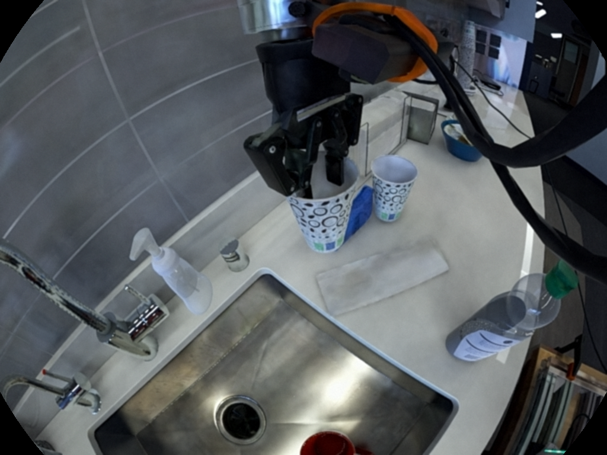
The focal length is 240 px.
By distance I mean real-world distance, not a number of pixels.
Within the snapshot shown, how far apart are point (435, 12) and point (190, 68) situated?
4.037 feet

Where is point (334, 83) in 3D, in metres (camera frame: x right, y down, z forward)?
(0.023, -0.105, 0.151)

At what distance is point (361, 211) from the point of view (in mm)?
421

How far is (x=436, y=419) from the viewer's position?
0.26 m

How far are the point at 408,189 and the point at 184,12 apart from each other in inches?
17.63

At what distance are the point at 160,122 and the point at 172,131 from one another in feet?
0.08

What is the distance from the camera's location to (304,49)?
4.93 inches

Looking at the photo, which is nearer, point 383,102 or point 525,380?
point 525,380

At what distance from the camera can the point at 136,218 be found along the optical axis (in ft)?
0.99

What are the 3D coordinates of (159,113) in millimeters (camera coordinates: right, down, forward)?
(-197, -156, 258)

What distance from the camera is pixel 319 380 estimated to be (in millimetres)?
424

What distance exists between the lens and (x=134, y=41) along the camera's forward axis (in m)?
0.18

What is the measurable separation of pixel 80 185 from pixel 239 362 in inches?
18.27

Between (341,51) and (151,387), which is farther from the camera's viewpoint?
(151,387)

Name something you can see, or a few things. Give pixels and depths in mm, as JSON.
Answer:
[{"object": "white patterned paper cup", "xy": [389, 198], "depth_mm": 398}, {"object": "large chrome faucet spout", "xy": [75, 307], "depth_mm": 196}, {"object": "blue bowl", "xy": [451, 146], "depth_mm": 558}, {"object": "clear paper towel holder", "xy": [373, 95], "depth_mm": 599}, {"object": "translucent soap pump bottle", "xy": [200, 294], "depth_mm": 363}, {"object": "white paper towel", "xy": [414, 266], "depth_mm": 385}]

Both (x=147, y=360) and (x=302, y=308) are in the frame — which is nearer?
(x=147, y=360)

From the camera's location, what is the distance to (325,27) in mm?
79

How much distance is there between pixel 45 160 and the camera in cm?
15.6
